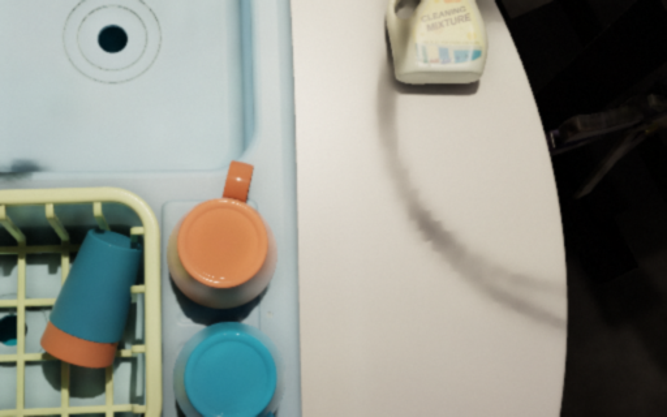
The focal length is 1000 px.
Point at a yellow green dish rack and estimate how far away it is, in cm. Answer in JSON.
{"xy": [65, 197], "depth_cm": 52.9}
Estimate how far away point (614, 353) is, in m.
1.76
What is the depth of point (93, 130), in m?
0.61
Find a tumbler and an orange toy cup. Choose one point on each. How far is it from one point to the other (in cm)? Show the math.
Tumbler: at (85, 355), depth ≈ 54.0 cm
Orange toy cup: at (210, 252), depth ≈ 49.7 cm
Difference across the image ≈ 9.3 cm
Depth difference = 54.0 − 49.7 = 4.3 cm
Total distance = √(difference across the image² + depth difference²) = √(9.3² + 4.3²) = 10.2 cm
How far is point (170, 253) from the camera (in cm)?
51.7
